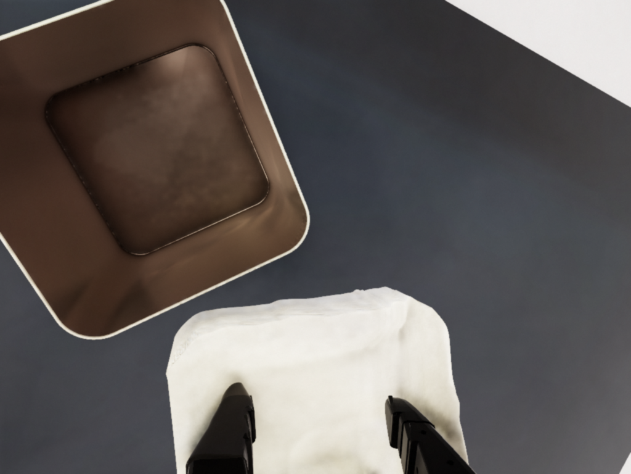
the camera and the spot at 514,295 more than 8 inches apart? Yes
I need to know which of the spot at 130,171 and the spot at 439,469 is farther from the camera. The spot at 130,171
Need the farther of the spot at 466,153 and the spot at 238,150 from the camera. The spot at 466,153
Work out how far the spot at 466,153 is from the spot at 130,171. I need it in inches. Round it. 6 inches
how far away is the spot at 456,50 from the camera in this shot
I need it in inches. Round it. 8 inches
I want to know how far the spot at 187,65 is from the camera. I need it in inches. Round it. 7 inches
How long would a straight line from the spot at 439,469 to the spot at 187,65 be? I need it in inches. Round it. 7 inches
